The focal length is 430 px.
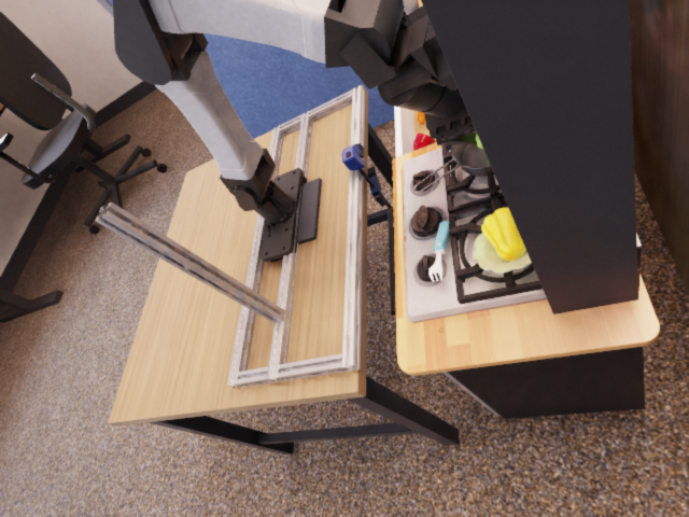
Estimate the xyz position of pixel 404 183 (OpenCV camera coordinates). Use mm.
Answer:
(98, -122, 695)

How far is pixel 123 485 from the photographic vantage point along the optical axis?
147.5cm

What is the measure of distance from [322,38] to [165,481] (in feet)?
4.804

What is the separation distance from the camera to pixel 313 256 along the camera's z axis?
745 mm

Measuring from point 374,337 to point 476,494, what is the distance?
18.36 inches

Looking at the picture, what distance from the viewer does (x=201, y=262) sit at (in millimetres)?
559

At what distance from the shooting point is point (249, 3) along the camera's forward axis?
0.402 metres

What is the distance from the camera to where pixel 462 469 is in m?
0.947

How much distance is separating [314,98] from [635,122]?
100.5cm

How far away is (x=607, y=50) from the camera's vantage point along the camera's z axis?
220 millimetres

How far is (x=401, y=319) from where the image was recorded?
59.1 centimetres

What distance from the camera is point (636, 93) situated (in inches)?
32.83

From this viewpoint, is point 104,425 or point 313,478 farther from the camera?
point 104,425

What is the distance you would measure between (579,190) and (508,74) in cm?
12.2

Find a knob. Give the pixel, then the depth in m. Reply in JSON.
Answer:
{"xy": [423, 222], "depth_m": 0.607}

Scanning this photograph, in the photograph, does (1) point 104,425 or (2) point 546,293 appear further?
(1) point 104,425

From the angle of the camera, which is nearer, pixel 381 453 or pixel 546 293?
pixel 546 293

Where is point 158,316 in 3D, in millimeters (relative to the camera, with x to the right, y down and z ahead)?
(-395, 123, 907)
